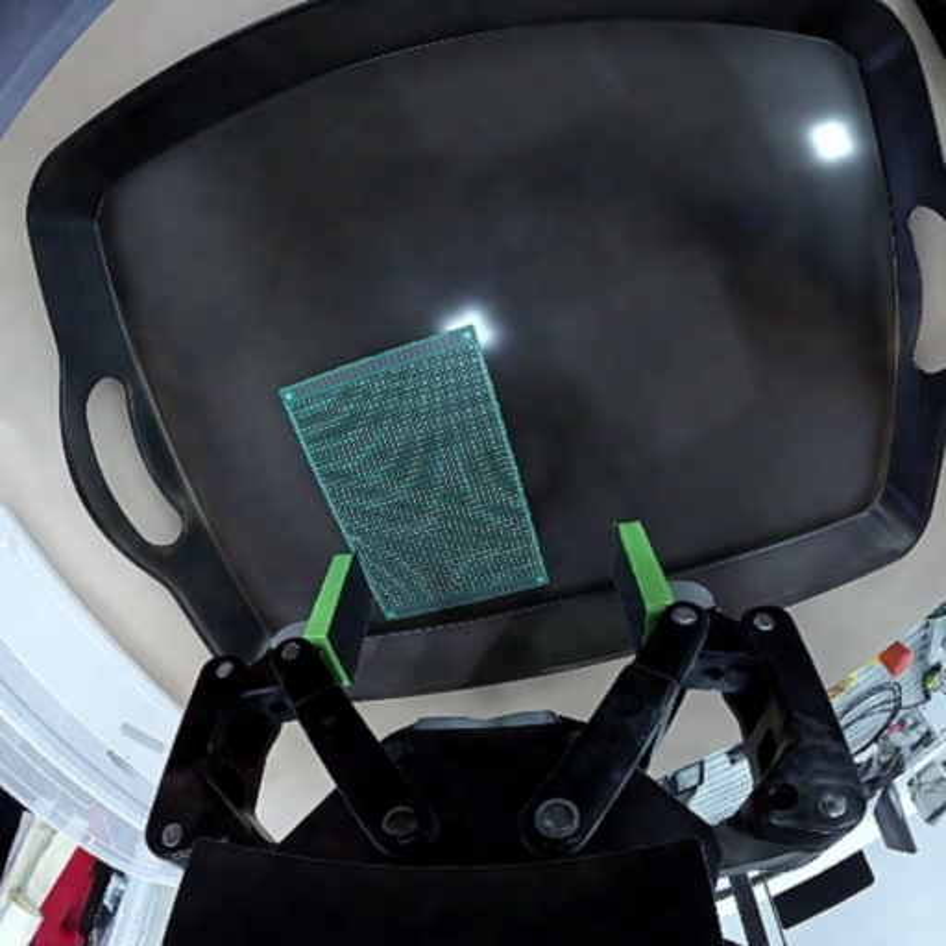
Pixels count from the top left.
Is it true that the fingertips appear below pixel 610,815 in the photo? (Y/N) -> N
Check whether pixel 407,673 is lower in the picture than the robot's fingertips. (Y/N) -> Y
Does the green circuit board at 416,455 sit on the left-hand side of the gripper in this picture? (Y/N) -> Y
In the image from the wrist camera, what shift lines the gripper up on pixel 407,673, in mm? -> 37 to the left, 92 down
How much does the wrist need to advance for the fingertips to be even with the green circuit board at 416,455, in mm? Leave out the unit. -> 39
